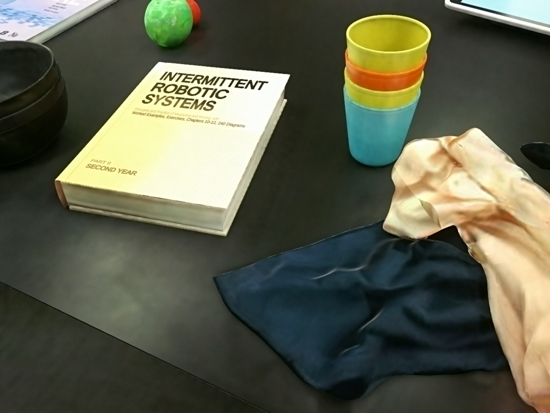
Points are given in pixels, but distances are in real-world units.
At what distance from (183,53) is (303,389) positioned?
564 mm

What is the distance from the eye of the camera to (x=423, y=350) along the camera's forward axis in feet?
1.191

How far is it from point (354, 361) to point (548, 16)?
604mm

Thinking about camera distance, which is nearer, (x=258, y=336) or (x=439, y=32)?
(x=258, y=336)

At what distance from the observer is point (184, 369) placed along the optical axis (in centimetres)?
38.0

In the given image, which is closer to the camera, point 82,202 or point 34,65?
point 82,202

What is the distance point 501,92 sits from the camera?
2.049 feet

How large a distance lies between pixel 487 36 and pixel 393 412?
0.610 meters

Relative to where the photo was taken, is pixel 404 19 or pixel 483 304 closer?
pixel 483 304

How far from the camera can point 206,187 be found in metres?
0.468

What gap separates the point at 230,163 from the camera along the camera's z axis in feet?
1.616

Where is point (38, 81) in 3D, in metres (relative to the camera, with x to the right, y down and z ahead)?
(-0.255, -0.134, 0.517)

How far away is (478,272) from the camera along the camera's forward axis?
0.396 m

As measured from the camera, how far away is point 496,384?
35.7 centimetres

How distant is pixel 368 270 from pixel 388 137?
6.29 inches

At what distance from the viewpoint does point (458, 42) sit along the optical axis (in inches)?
28.51

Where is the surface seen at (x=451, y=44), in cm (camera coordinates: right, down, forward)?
(26.5, -24.4, 72.2)
